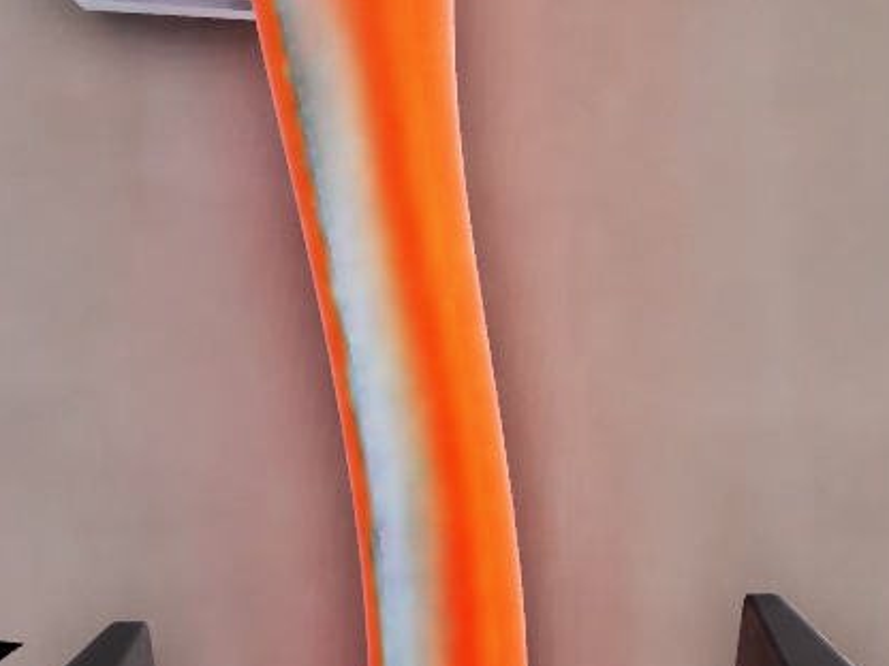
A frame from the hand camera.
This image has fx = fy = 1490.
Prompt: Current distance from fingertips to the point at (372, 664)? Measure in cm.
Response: 1.2 cm.

